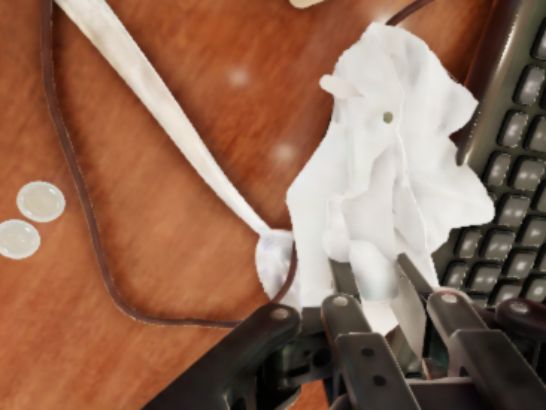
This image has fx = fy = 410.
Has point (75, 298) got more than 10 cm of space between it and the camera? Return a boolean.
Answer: True
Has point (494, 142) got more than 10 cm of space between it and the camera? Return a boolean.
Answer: True
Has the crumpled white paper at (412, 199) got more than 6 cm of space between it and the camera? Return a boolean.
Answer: True
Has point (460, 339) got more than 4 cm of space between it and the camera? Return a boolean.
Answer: True
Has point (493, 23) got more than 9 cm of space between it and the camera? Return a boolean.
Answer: True
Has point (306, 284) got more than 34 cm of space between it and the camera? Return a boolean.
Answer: False
